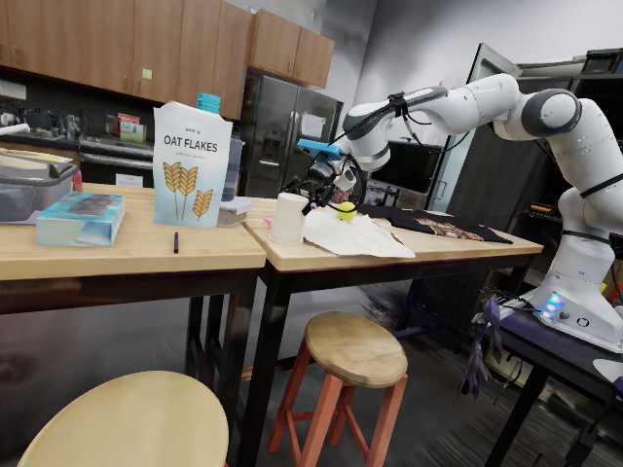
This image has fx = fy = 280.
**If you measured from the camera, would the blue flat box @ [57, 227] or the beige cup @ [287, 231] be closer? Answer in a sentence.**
Of the beige cup @ [287, 231] and the blue flat box @ [57, 227], the one nearer the lens is the blue flat box.

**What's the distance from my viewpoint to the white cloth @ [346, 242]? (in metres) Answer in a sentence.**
In this image, the depth of the white cloth @ [346, 242] is roughly 0.85 m.

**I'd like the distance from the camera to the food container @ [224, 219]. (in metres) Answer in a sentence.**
The distance from the camera to the food container @ [224, 219] is 0.76 m.

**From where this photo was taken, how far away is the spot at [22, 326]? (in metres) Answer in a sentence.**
From where the picture was taken, the spot at [22, 326] is about 1.45 m away.

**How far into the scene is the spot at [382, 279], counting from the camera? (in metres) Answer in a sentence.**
Measured from the camera, the spot at [382, 279] is 0.92 m away.

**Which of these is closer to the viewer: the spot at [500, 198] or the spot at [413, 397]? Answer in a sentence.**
Measured from the camera, the closer of the spot at [500, 198] and the spot at [413, 397] is the spot at [413, 397].

